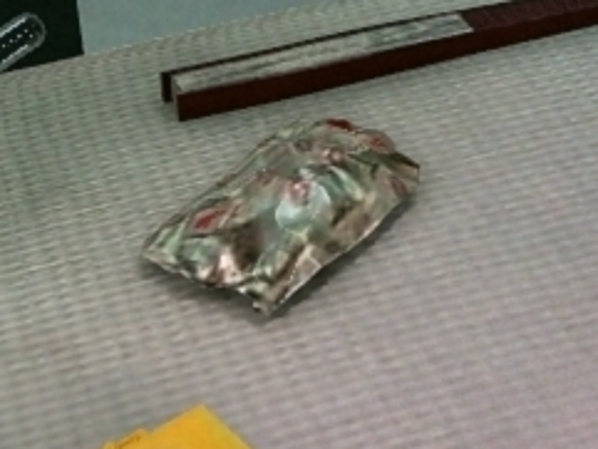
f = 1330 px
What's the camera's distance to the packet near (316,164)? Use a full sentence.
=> From the lens, the packet near (316,164) is about 0.71 m away.
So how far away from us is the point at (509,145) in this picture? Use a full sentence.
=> The camera's distance to the point at (509,145) comes out to 0.77 m.
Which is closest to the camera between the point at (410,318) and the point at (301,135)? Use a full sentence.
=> Between the point at (410,318) and the point at (301,135), the one closer to the camera is the point at (410,318).
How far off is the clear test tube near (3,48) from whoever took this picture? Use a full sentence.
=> Along the camera's viewing axis, the clear test tube near (3,48) is 0.74 m out.
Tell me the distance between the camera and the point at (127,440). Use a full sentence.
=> The point at (127,440) lies at roughly 0.58 m from the camera.
